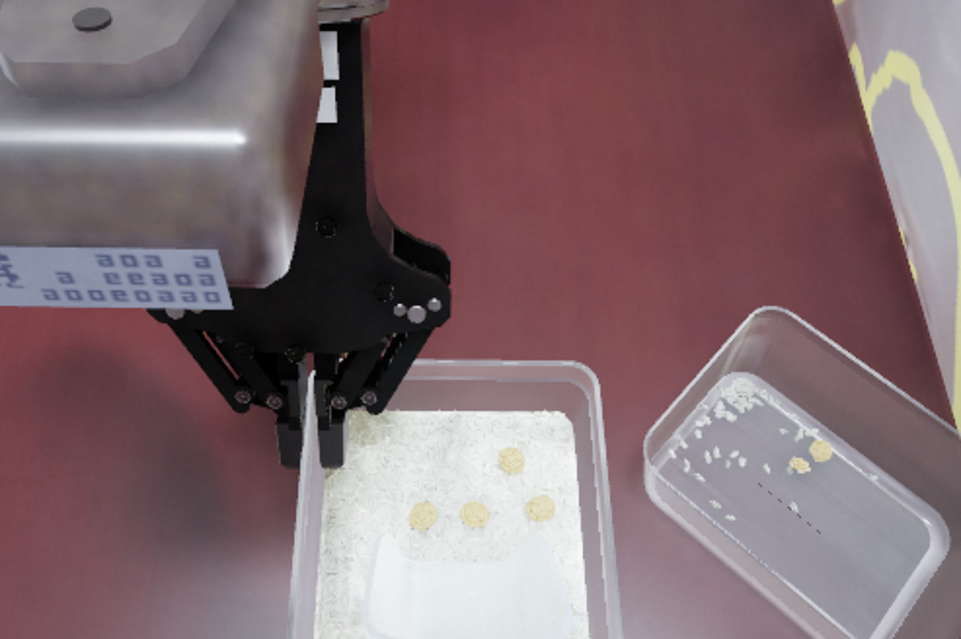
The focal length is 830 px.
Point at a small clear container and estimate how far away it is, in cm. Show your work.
Pixel: (960, 507)
Edge pixels: (766, 599), (911, 397)
Apparent size = √((911 − 766)² + (599 − 397)²) = 249 px
Physical size ≈ 10.8 cm
Distance from the camera = focal length × physical size ÷ apparent size = 830 × 10.8 ÷ 249 = 36.0 cm
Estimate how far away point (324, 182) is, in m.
0.227
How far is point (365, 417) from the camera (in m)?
0.323
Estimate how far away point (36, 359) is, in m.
0.425
